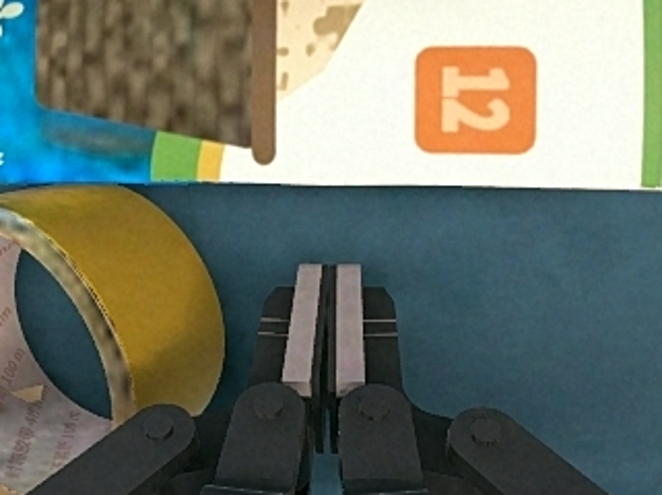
Any idea how far the yellow tape roll at (147, 306) is from the surface at (607, 180)? Answer in millimetres. Digits only.
108

What is the direct line distance between the surface at (36, 359) and the surface at (48, 409)? Answer in millimetres. Digits only.
22

So how far is the surface at (87, 258) from the surface at (427, 331)? Answer in millimetres. Digits only.
92

What distance separates the yellow tape roll at (147, 306) from the camera? Answer in millimetres. Digits only.
150

